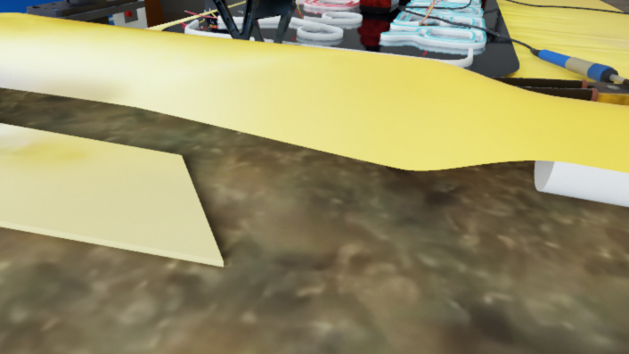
**Depth of the point at (602, 191) from the viewer in m?**
0.269m

**How far does the cream rectangular slab seen at (110, 206) lie from the point of view of this shot in m?**
0.260m

**Give me the depth of the red black cordless drill seen at (379, 1). Use m.**
0.837m

**Which has the larger distance to the camera, the point at (76, 331) or the blue soldering iron seen at (582, 65)?**
the blue soldering iron seen at (582, 65)

**Work out how far the point at (619, 235) is from the camera's viewpoint. Use m.**
0.261m

**Distance of the blue soldering iron seen at (582, 65) relative to the cream rectangular slab seen at (110, 206) in m?**
0.537m

